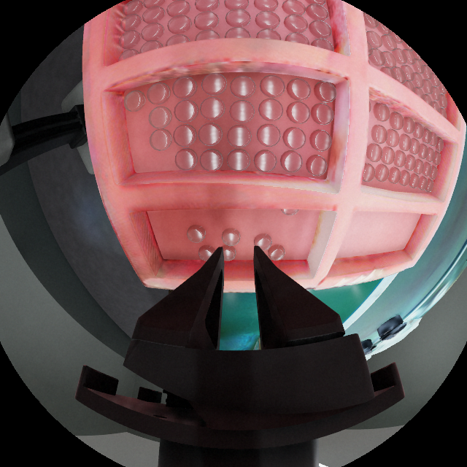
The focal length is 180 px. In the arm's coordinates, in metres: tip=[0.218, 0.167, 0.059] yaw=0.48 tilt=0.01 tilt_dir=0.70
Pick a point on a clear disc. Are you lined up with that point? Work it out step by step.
Clear disc: at (232, 237)
Going straight down, the gripper lands at: (238, 237)
Gap right in the image ≈ -0.004 m
Gap up in the image ≈ 0.001 m
Image right, in the arm's axes = (cos(yaw), sin(yaw)) = (cos(0.48), sin(0.48)) = (0.887, 0.462)
Image up, in the arm's axes = (-sin(yaw), cos(yaw)) = (-0.462, 0.887)
Move = gap right * image right + gap up * image up = -0.004 * (0.887, 0.462) + 0.001 * (-0.462, 0.887) = (-0.004, -0.001) m
New position = tip + move = (0.218, 0.167) + (-0.004, -0.001) = (0.214, 0.166) m
Length of the move = sqrt((-0.004)^2 + (-0.001)^2) = 0.004 m
Lined up (within 0.02 m)? 0.004 < 0.02, so yes
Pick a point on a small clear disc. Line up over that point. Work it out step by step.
Small clear disc: at (195, 237)
Going straight down, the gripper lands at: (238, 237)
Gap right in the image ≈ -0.032 m
Gap up in the image ≈ 0.002 m
Image right, in the arm's axes = (cos(yaw), sin(yaw)) = (cos(0.48), sin(0.48)) = (0.887, 0.462)
Image up, in the arm's axes = (-sin(yaw), cos(yaw)) = (-0.462, 0.887)
Move = gap right * image right + gap up * image up = -0.032 * (0.887, 0.462) + 0.002 * (-0.462, 0.887) = (-0.029, -0.013) m
New position = tip + move = (0.218, 0.167) + (-0.029, -0.013) = (0.189, 0.154) m
Length of the move = sqrt((-0.029)^2 + (-0.013)^2) = 0.032 m
Lined up before the move (within 0.02 m)? 0.032 >= 0.02, so no
